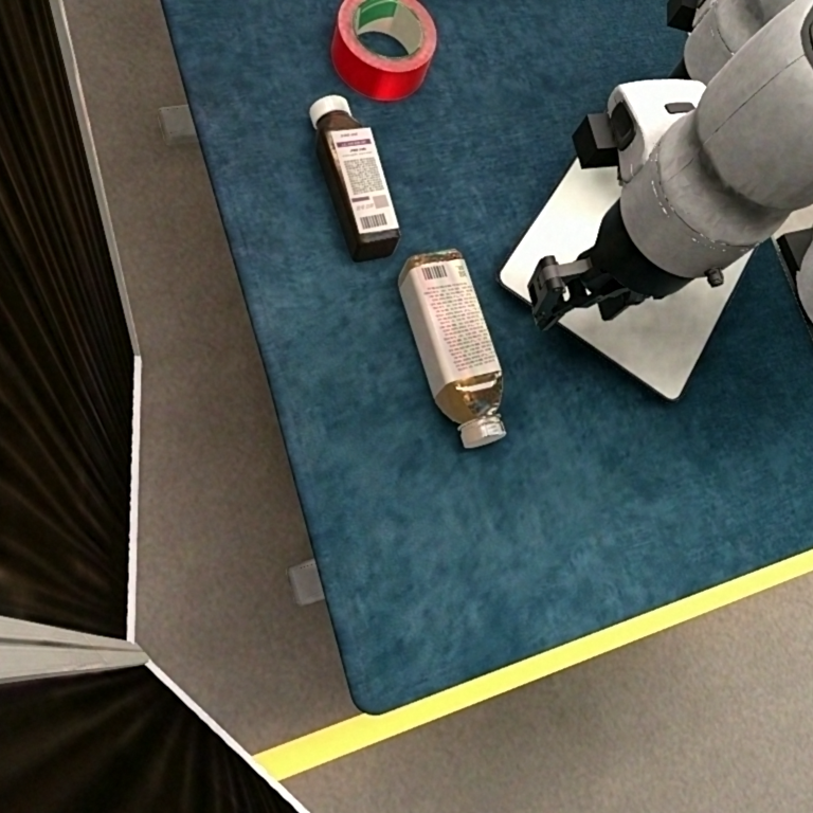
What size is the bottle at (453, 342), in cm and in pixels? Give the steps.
Real size: about 16.0 cm
Opposite edges: (424, 254), (478, 418)
Size in the image = sqrt((478 - 424)^2 + (418 - 254)^2) = 173 px
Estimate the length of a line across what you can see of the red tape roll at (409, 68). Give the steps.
Real size: about 10.7 cm
Opposite edges: (331, 49), (434, 49)
Size in the image = 434 - 331 = 103 px
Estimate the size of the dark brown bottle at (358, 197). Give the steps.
Real size: about 15.0 cm
Opposite edges: (334, 110), (376, 259)
Size in the image = sqrt((376 - 334)^2 + (259 - 110)^2) = 155 px
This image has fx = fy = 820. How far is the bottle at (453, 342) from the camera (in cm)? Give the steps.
Distance from the camera = focal length * real size / size in the image = 820 * 16.0 / 173 = 75.8 cm
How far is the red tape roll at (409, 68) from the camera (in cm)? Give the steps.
Distance from the camera = focal length * real size / size in the image = 820 * 10.7 / 103 = 85.2 cm
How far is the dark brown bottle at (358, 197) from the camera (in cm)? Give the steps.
Distance from the camera = focal length * real size / size in the image = 820 * 15.0 / 155 = 79.4 cm
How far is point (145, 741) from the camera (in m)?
0.590
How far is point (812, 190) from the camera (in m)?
0.417
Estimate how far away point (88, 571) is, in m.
0.827
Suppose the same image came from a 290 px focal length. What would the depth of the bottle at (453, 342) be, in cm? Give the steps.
Distance from the camera = focal length * real size / size in the image = 290 * 16.0 / 173 = 26.8 cm
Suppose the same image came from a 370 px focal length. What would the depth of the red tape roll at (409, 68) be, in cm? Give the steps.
Distance from the camera = focal length * real size / size in the image = 370 * 10.7 / 103 = 38.4 cm
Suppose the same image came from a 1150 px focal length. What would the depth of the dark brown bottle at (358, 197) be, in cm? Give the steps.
Distance from the camera = focal length * real size / size in the image = 1150 * 15.0 / 155 = 111.3 cm
